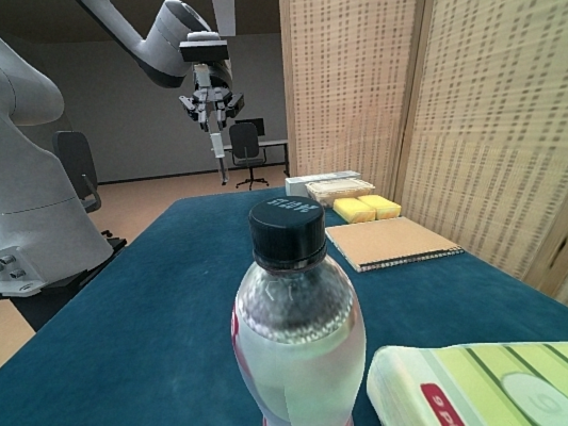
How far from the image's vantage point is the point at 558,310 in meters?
0.264

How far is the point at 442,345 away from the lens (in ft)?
0.757

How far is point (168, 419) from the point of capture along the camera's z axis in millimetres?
181

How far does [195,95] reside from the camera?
0.408 metres

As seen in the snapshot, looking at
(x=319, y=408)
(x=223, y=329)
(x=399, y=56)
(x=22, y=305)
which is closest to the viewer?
(x=319, y=408)

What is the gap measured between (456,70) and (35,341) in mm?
1155

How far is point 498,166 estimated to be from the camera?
622 mm

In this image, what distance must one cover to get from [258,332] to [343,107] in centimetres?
90.3

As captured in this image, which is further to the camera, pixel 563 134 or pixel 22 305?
pixel 563 134

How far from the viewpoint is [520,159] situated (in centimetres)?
57.8

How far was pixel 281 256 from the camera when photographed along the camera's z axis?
70 millimetres

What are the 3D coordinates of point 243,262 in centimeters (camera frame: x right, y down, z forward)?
(-8.3, 9.9, 39.5)

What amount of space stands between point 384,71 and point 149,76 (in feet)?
2.506

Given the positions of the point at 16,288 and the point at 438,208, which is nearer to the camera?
the point at 16,288

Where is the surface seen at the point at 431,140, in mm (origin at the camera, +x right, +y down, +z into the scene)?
(544, -271, 774)

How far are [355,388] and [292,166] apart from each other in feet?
2.914

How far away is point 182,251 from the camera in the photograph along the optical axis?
0.446 m
